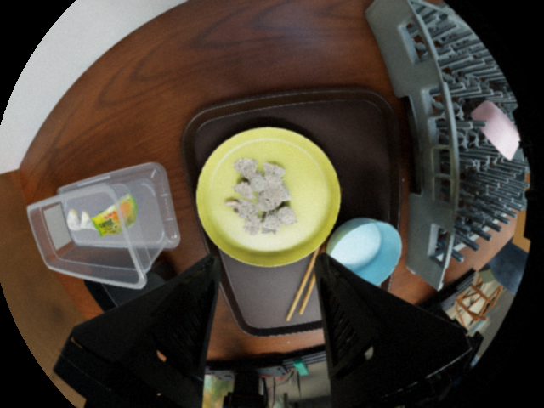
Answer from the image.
depth of the clear plastic bin near (147, 237): 21 cm
camera range to the yellow plate near (301, 236): 27 cm
the surface at (272, 223) camera depth: 25 cm
the surface at (82, 100) observed depth: 20 cm
depth reading for the surface at (137, 122): 23 cm
estimated depth of the surface at (164, 339): 4 cm
the surface at (223, 189) distance to camera: 25 cm
range to the surface at (398, 221): 26 cm
